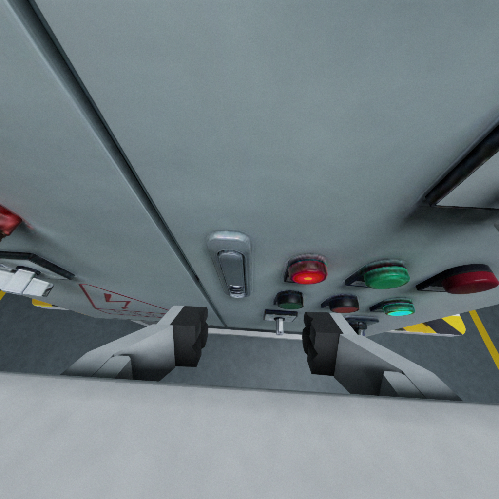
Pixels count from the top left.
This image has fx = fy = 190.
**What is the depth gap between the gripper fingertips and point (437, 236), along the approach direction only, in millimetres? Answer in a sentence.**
Along the tool axis, point (437, 236) sits beyond the tool tip by 38 mm.

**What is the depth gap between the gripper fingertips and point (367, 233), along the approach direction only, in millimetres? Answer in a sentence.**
Along the tool axis, point (367, 233) sits beyond the tool tip by 39 mm.

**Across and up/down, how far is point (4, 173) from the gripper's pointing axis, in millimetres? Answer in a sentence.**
The in-plane displacement from the gripper axis to point (4, 173) amounts to 125 mm to the left and 69 mm up.

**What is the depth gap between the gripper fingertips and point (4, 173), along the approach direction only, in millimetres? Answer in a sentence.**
Along the tool axis, point (4, 173) sits beyond the tool tip by 14 mm.

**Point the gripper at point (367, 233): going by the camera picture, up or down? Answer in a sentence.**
To point right at point (367, 233), the image-frame shift for the gripper is up.

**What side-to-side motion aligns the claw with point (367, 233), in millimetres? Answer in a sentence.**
The TCP must translate sideways to align with point (367, 233), by 67 mm to the right.

